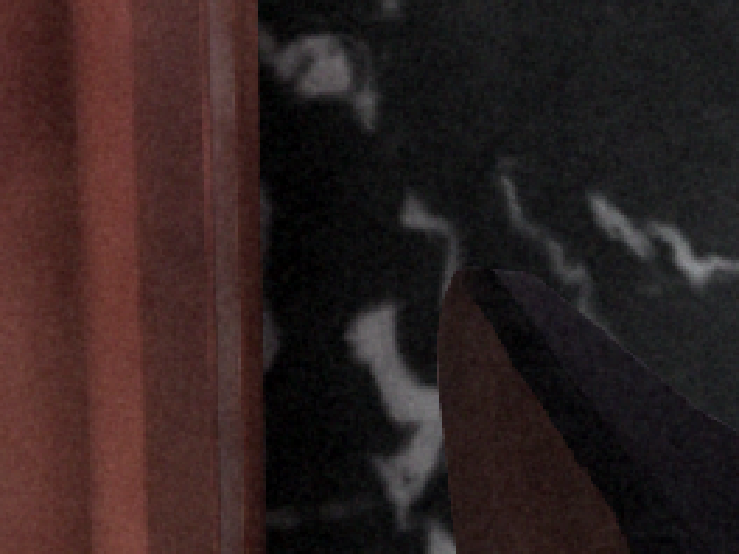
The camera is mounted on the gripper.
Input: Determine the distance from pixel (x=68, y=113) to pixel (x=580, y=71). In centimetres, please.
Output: about 5.0 cm
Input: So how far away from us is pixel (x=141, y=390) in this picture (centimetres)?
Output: about 15.0 cm
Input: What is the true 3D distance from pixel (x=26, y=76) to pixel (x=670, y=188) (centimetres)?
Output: about 6.2 cm
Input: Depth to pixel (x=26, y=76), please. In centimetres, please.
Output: about 16.0 cm
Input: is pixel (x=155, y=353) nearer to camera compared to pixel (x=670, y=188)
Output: yes
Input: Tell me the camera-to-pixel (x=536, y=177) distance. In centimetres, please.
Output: about 18.6 cm
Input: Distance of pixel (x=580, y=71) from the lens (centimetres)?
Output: about 18.3 cm
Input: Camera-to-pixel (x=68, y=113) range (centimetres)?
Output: about 16.1 cm
